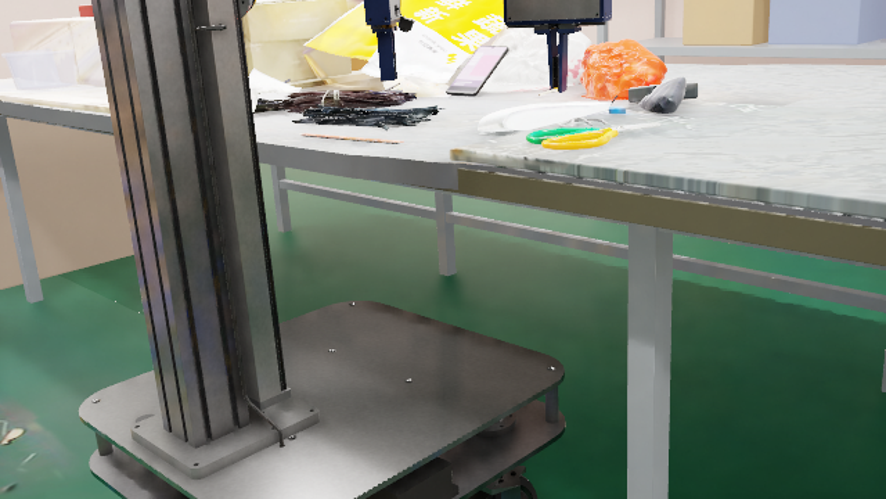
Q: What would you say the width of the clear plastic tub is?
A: 10 centimeters
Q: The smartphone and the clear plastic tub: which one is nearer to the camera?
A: the smartphone
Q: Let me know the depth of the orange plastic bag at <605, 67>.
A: 163 centimeters
